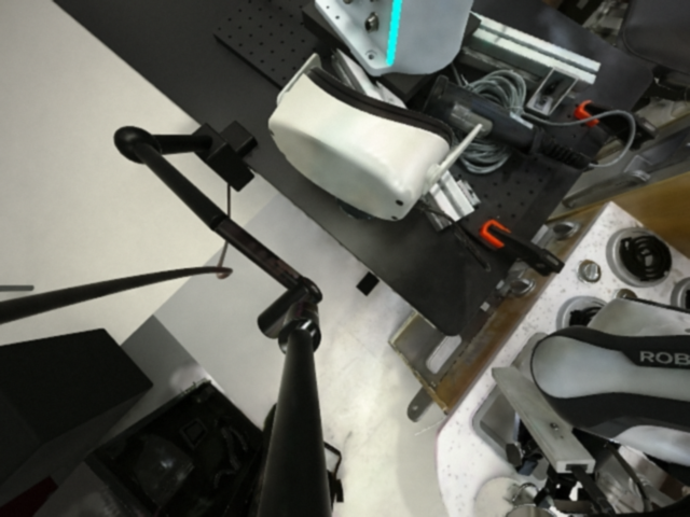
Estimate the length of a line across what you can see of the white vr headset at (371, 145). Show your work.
Actual size ≈ 16.7 cm
Edge pixels: (277, 105), (441, 176)
Size in pixels = sqrt((441 - 277)^2 + (176 - 105)^2) = 179 px
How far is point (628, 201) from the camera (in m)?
0.462
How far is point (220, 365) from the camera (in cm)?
96.1
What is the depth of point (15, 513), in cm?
77.9
